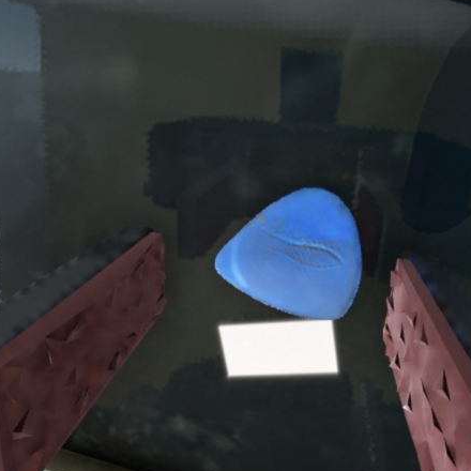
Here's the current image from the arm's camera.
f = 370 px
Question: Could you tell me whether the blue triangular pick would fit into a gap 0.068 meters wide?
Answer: yes

